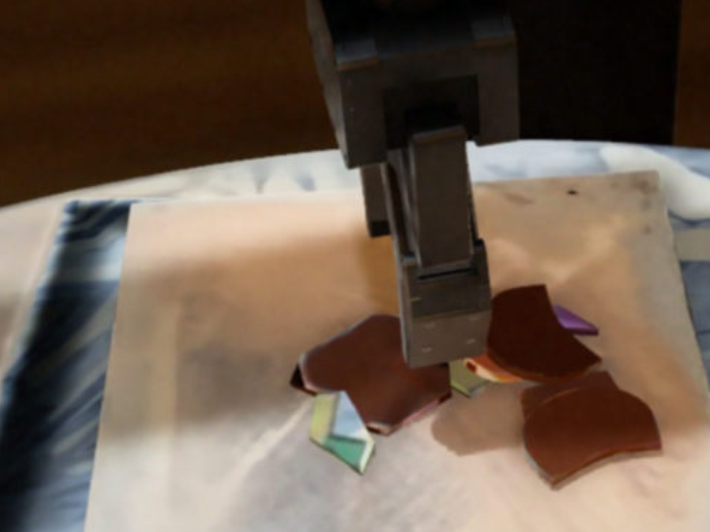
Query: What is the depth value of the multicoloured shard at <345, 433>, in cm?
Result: 60.0 cm, roughly.
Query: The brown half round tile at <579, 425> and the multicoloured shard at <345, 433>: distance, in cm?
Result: About 8.3 cm apart.
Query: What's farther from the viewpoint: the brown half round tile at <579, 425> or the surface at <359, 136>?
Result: The brown half round tile at <579, 425> is further away.
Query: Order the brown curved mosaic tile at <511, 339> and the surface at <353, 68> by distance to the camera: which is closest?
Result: That would be the surface at <353, 68>.
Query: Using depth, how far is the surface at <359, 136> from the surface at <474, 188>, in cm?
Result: 21.5 cm or so.
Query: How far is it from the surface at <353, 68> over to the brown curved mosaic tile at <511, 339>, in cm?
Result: Roughly 16.9 cm in a straight line.
